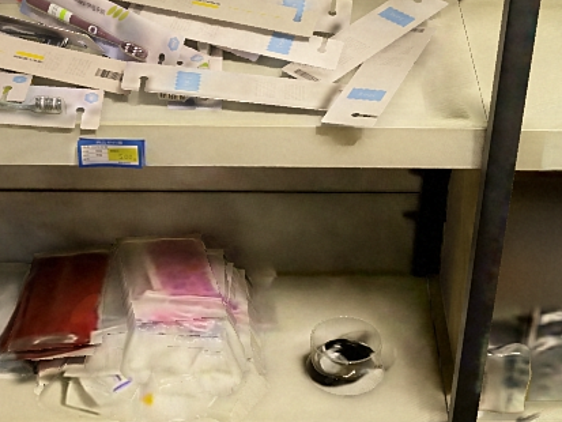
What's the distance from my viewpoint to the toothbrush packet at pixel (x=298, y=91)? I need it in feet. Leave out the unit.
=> 4.7
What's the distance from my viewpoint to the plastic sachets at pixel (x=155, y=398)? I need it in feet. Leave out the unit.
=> 5.4
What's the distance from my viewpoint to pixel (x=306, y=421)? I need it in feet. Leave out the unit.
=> 5.5
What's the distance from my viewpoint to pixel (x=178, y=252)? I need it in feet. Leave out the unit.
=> 5.8
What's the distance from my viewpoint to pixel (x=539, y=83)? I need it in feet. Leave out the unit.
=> 4.9
